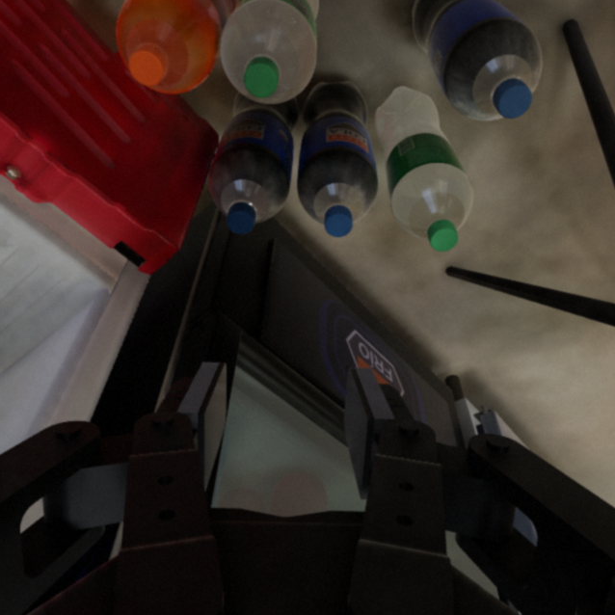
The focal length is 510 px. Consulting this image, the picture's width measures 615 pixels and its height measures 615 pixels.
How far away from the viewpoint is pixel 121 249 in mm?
504

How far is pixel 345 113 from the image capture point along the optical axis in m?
0.649

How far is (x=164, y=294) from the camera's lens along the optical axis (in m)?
0.693

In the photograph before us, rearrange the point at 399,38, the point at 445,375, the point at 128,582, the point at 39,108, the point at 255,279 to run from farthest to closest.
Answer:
the point at 445,375
the point at 399,38
the point at 255,279
the point at 39,108
the point at 128,582

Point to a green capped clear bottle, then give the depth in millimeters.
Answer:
(416, 160), 579 millimeters

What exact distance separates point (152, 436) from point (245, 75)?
15.50 inches

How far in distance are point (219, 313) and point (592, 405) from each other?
42.44 inches

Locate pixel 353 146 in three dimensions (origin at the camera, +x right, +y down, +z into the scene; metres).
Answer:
(0.051, -0.181, 0.576)

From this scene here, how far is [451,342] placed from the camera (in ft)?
3.679

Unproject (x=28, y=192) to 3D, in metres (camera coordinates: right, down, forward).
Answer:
(-0.240, -0.099, 0.441)

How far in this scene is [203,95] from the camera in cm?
79.0

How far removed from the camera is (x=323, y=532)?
0.271ft

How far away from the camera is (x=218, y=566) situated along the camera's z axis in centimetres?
6.3

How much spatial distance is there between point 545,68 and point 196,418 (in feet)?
2.695

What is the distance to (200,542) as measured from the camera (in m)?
0.067

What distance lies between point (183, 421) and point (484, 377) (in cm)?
117.1

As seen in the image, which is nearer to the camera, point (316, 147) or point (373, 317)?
point (316, 147)

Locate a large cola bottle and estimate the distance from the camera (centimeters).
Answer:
(253, 153), 55.6 centimeters

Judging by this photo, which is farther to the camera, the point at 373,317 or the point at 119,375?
the point at 373,317
